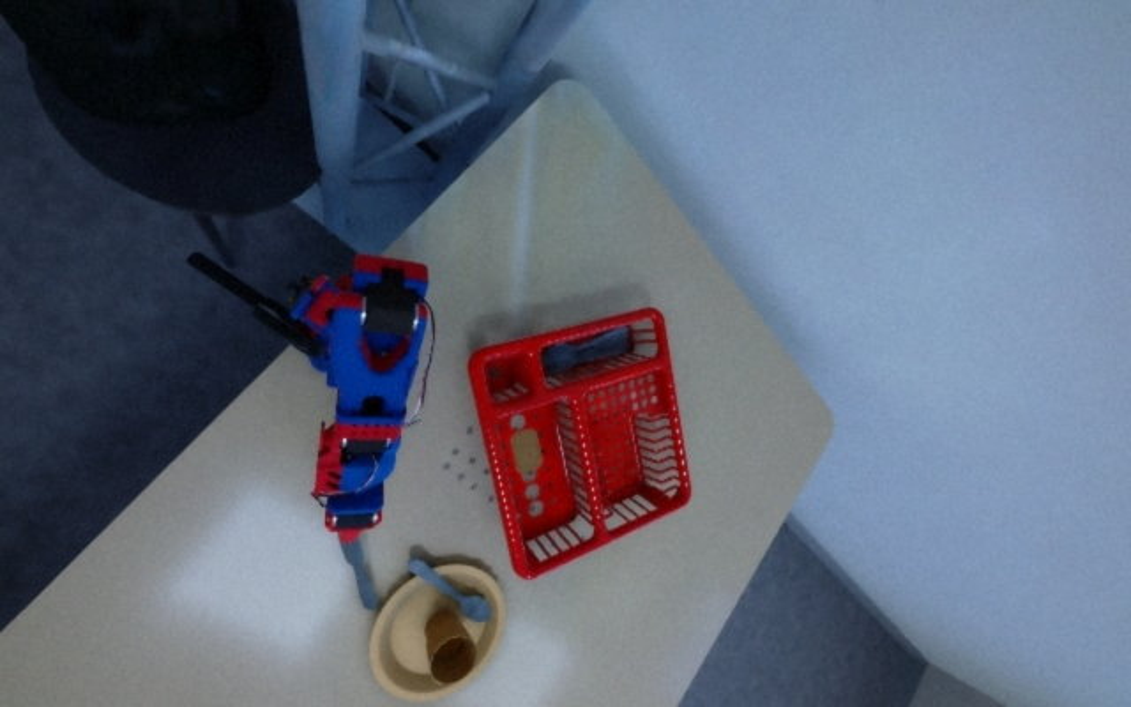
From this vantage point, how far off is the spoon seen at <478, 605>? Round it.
In this image, the depth of the spoon seen at <478, 605> is roughly 60 cm.
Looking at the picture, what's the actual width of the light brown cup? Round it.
Width-wise, the light brown cup comes in at 6 cm.
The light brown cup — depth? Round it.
The camera sees the light brown cup at a depth of 57 cm.
